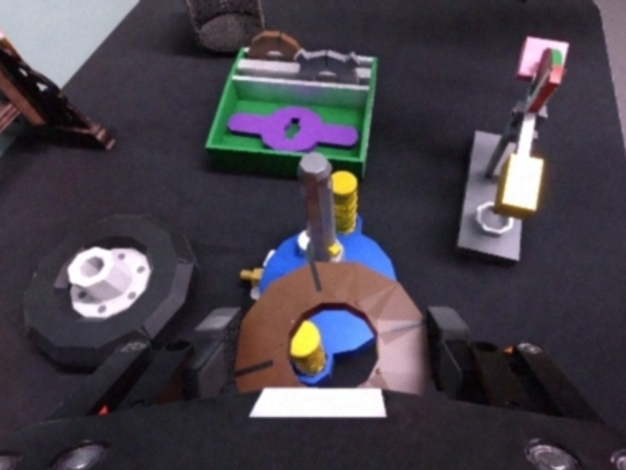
Does the TCP fall short of the grey stand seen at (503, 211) after 90 mm along its heading? (yes/no)
Answer:
yes
How far across, left or right, is the wheel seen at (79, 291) from the jaws?
Answer:
191 mm to the left
The flat rotor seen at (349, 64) relative to the end effector axis, up/down, as seen from the wrist camera?
Answer:
152 mm up
